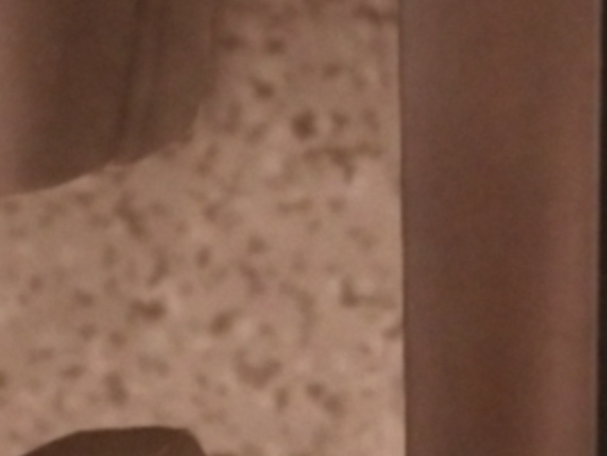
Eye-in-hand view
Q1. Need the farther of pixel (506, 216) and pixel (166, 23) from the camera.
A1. pixel (166, 23)

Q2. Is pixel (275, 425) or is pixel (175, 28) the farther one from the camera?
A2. pixel (275, 425)

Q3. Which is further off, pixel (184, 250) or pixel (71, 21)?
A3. pixel (184, 250)

